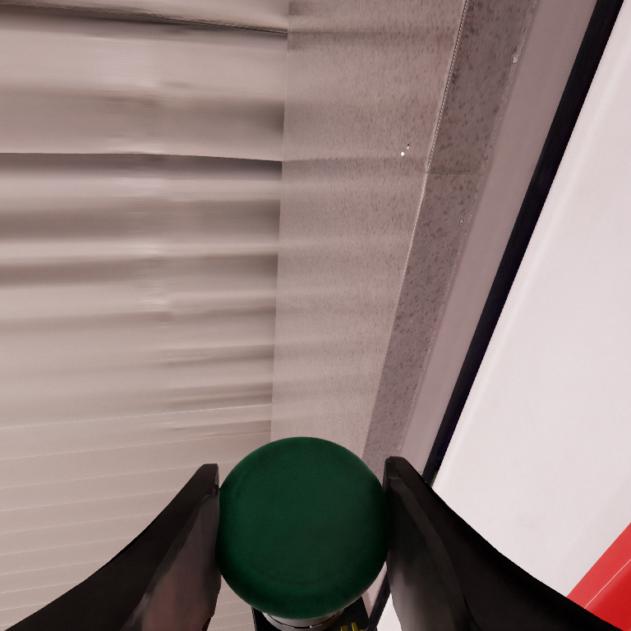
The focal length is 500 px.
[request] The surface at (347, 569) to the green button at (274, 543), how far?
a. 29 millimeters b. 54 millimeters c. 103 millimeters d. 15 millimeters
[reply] d. 15 millimeters
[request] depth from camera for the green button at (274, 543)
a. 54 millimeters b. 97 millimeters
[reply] b. 97 millimeters
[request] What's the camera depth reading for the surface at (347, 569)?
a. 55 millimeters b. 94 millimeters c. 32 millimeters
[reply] b. 94 millimeters
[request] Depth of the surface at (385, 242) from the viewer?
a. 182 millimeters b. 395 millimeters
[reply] b. 395 millimeters
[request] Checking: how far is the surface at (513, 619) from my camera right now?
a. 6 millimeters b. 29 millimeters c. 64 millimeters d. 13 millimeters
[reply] c. 64 millimeters
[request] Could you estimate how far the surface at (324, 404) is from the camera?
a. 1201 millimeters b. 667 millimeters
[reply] b. 667 millimeters
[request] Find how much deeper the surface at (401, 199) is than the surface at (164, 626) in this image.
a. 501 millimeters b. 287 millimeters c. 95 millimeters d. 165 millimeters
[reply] b. 287 millimeters
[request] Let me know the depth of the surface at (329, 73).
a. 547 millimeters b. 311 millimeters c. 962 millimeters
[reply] a. 547 millimeters
